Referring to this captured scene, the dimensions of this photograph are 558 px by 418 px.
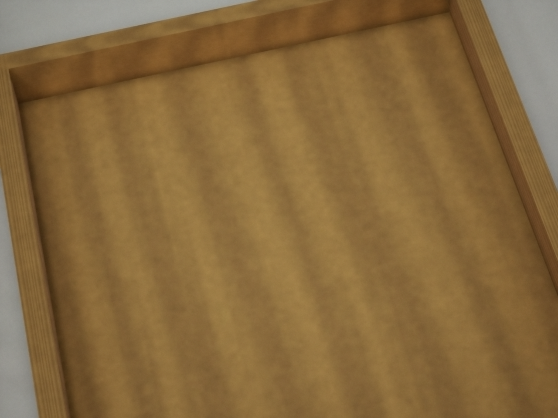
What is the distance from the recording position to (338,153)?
711 millimetres

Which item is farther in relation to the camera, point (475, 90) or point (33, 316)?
point (475, 90)

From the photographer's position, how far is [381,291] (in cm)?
66.9

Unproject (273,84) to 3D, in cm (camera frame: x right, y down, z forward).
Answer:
(-0.2, -4.3, 73.6)

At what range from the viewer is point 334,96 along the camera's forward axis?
0.729 metres

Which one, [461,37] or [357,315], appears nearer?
[357,315]

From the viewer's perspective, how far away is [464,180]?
69.7cm

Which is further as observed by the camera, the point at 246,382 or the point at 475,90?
the point at 475,90

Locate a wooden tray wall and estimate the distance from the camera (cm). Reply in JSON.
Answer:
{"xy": [498, 103], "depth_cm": 69.5}

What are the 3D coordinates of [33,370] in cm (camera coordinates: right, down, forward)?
(-7.3, 4.8, 64.0)

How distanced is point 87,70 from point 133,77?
1.7cm

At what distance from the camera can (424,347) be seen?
65.3 centimetres

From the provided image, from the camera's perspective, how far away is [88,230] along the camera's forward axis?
699 mm

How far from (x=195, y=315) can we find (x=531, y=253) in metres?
0.107

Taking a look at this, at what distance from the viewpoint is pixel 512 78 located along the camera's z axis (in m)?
0.702

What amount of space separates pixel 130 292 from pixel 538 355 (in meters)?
0.131

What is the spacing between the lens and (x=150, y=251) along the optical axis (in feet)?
2.265

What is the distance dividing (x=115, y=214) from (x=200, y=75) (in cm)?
6.8
